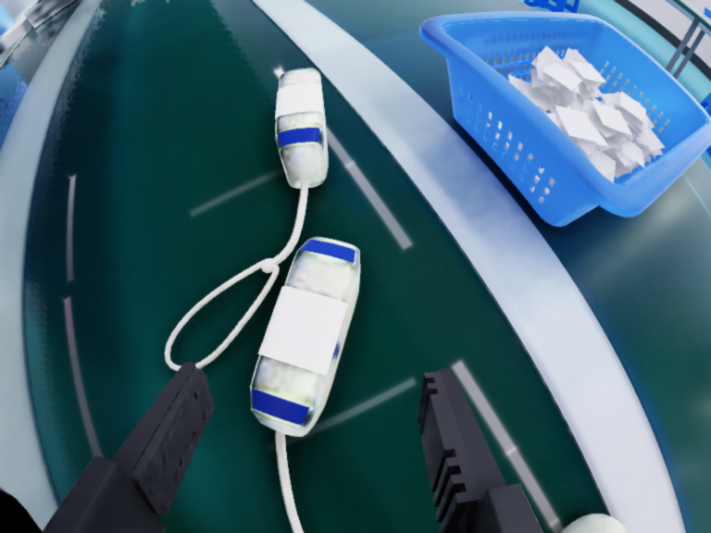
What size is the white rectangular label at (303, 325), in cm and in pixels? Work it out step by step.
True size ~ 2.9 cm
Edge pixels: (292, 364), (314, 293)
Apparent size = sqrt((314 - 292)**2 + (364 - 293)**2) = 74 px
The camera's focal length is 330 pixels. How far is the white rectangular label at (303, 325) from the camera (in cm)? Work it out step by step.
Distance from the camera = focal length * true size / apparent size = 330 * 2.9 / 74 = 12.9 cm
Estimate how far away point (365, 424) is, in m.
0.142
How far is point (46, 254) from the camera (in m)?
0.183
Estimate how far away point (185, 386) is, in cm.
6.9
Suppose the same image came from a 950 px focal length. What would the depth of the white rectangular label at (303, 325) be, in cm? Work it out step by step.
Distance from the camera = focal length * true size / apparent size = 950 * 2.9 / 74 = 37.2 cm
